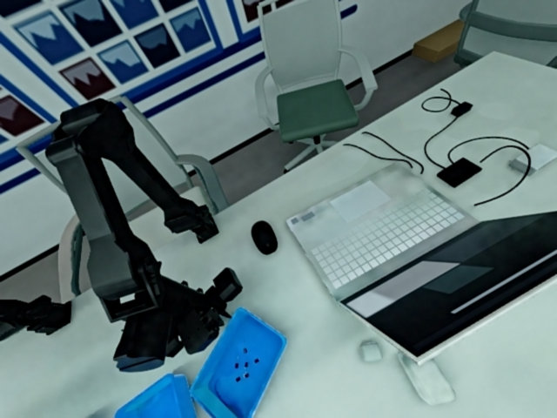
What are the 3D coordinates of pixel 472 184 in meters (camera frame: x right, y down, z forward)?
(0.492, -0.063, 0.540)

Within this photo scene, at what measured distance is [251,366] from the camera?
438mm

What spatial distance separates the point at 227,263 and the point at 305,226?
232mm

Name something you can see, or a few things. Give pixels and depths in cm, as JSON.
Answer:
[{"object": "laptop", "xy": [391, 286], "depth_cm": 37.9}, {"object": "blue plastic bin", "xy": [225, 350], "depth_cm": 46.0}, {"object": "black computer mouse", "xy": [265, 244], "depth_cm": 54.8}, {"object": "small white block", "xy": [367, 349], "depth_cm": 39.3}, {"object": "black hub", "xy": [464, 174], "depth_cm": 54.3}]

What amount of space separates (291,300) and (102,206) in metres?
0.40

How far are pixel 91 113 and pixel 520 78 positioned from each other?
115.8cm

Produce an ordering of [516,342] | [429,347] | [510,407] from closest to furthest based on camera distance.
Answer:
[429,347], [510,407], [516,342]

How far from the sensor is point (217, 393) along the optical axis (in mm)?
427

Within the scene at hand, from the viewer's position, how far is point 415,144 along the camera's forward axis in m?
0.64

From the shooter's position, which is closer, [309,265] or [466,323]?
[466,323]

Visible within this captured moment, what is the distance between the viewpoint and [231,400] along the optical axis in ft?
1.36

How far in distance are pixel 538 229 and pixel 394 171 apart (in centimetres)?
31.1

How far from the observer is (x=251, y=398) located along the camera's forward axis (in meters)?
0.41

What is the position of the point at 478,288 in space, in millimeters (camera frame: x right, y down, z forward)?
(242, 97, 258)

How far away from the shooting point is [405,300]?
1.037 ft

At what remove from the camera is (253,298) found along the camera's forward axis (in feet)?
1.67

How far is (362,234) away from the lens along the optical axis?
0.51 metres

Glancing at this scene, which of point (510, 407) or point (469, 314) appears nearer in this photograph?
point (469, 314)
